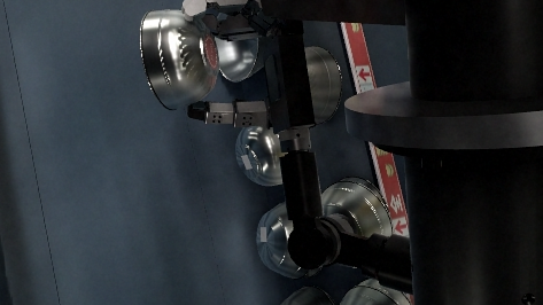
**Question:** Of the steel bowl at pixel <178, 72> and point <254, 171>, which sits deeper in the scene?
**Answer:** point <254, 171>

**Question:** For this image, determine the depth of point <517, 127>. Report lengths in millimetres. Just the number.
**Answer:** 237

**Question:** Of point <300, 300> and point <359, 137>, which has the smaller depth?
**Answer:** point <359, 137>

